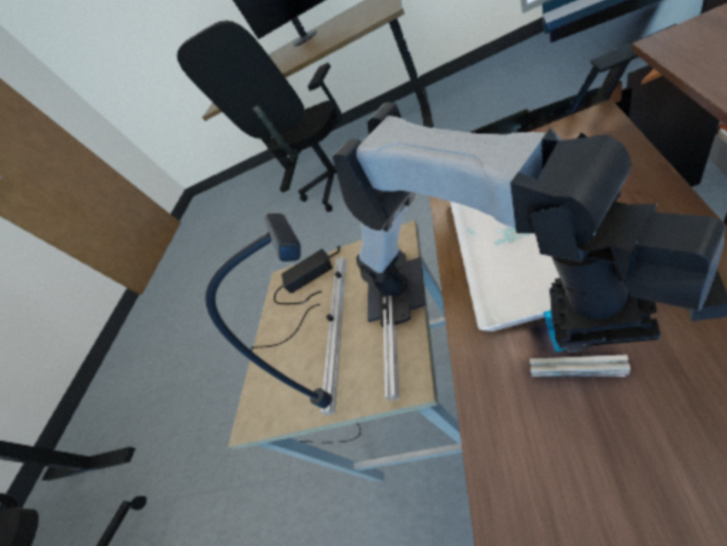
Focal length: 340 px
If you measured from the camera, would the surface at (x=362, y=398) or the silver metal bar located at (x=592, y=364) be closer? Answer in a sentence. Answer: The silver metal bar located at (x=592, y=364) is nearer.
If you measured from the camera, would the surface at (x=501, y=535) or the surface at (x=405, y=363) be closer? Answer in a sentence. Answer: The surface at (x=501, y=535) is nearer.
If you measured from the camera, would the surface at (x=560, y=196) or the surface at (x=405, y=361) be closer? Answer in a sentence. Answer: The surface at (x=560, y=196) is nearer.
